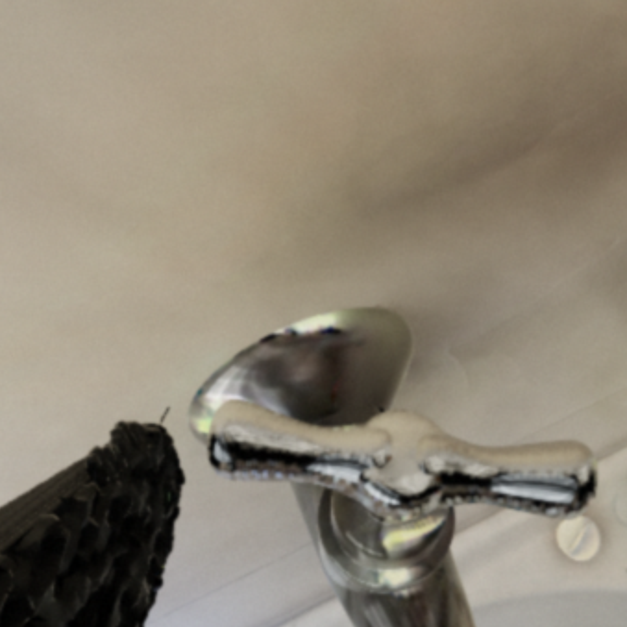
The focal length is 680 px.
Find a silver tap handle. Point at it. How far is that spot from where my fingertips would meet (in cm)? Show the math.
Where the fingertips would meet: at (421, 466), depth ≈ 9.9 cm
Silver tap handle: at (398, 474), depth ≈ 9.5 cm
Ahead = object depth - fingertip depth = 9.5 - 9.9 = -0.4 cm
Right of the fingertips ≈ -0.3 cm
Down from the fingertips ≈ 0.0 cm
Total distance = √(ahead² + right² + down²) = √((-0.4)² + (-0.3)² + 0.0²) = 0.5 cm
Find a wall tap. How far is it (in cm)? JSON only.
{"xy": [383, 579], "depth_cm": 11.6}
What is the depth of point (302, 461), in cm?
9.7
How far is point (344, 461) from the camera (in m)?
0.096
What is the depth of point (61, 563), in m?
0.070
